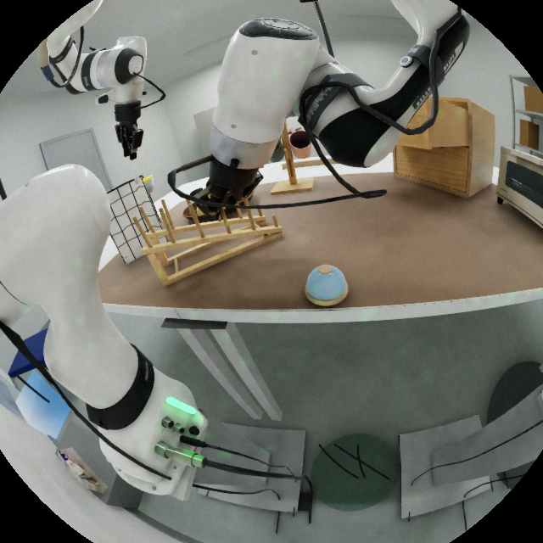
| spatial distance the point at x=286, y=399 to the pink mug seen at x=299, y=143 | 1082 mm. |
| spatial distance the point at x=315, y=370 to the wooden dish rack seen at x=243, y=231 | 812 mm. |
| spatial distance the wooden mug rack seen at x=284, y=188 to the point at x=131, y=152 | 545 mm. |
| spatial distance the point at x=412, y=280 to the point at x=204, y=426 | 403 mm. |
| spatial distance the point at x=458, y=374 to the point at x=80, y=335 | 1295 mm. |
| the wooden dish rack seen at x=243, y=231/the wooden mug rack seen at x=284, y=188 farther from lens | The wooden mug rack. |
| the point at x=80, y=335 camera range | 153 mm. |
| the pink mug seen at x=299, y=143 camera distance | 766 mm. |
